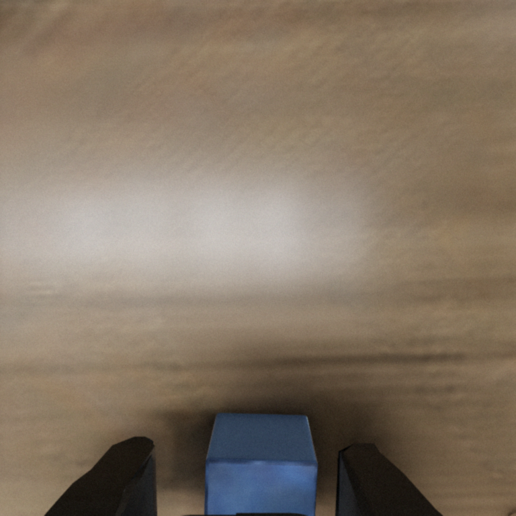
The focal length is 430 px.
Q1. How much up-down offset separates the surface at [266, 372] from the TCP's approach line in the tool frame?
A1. Up: 27 mm

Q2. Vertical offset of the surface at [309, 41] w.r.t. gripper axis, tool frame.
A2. Up: 127 mm

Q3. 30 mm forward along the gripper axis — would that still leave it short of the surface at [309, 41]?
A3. No

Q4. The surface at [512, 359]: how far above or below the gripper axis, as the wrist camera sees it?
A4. Up: 31 mm

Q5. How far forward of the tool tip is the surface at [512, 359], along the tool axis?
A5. Roughly 13 mm

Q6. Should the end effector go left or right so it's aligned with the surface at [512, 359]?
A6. Right

